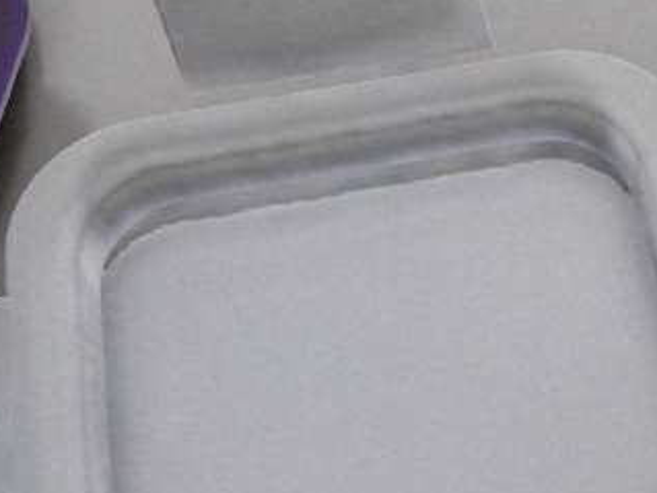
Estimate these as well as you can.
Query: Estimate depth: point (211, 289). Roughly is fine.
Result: About 10 centimeters.
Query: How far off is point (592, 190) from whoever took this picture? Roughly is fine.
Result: About 10 centimeters.
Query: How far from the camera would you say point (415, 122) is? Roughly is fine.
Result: About 10 centimeters.
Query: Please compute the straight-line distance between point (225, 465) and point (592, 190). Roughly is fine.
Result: About 4 centimeters.
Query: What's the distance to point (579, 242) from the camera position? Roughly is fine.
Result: About 10 centimeters.
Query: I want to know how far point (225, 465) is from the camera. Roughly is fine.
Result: About 9 centimeters.
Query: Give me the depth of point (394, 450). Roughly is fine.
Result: About 9 centimeters.
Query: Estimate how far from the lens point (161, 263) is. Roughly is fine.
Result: About 10 centimeters.
